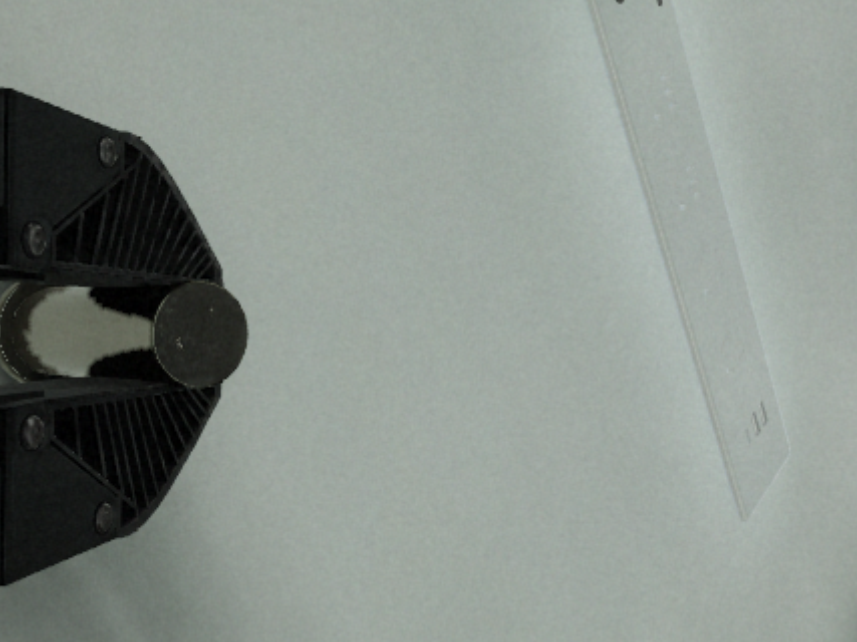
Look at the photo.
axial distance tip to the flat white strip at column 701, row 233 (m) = 0.245
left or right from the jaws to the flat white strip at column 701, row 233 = right
